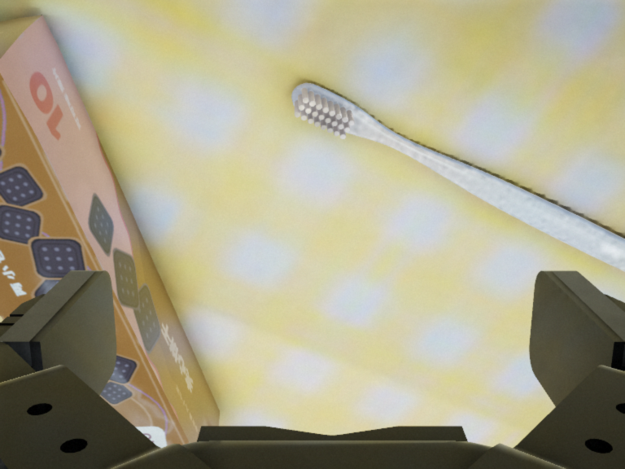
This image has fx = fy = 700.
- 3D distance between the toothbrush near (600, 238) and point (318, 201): 13.4 centimeters
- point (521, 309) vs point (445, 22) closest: Point (445, 22)
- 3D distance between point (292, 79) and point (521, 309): 17.4 centimeters
